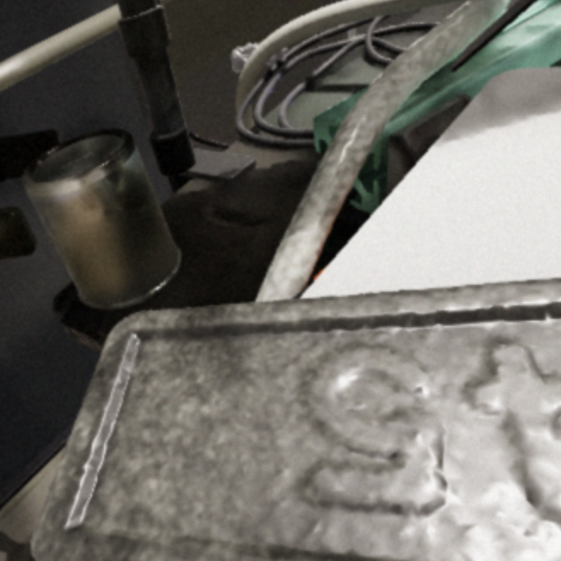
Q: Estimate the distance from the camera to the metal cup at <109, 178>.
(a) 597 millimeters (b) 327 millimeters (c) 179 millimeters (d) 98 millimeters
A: c
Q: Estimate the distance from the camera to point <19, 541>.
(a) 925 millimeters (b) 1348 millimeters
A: a
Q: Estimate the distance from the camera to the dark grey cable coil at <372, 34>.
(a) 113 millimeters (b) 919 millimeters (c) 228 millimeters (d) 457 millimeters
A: d
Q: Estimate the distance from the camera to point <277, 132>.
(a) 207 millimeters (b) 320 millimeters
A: b
